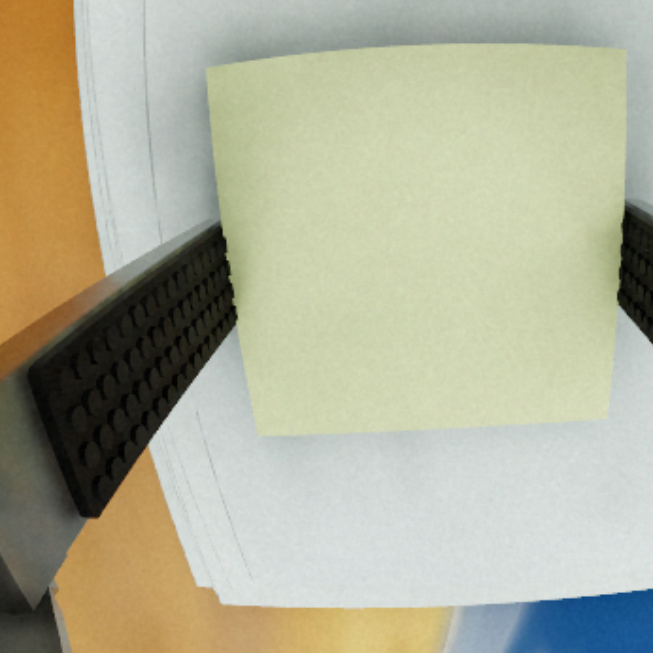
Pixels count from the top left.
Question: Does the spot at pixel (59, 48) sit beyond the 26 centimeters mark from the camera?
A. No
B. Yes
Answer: A

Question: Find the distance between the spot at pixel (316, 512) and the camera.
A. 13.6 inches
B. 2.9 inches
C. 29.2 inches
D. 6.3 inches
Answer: D

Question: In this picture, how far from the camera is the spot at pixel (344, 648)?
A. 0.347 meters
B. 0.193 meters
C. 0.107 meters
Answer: B

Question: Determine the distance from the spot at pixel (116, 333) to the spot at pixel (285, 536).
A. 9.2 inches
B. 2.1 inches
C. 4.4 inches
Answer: C

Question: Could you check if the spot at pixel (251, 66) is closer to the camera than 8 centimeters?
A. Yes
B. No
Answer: B

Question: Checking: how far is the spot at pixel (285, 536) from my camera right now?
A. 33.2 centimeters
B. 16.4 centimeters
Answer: B

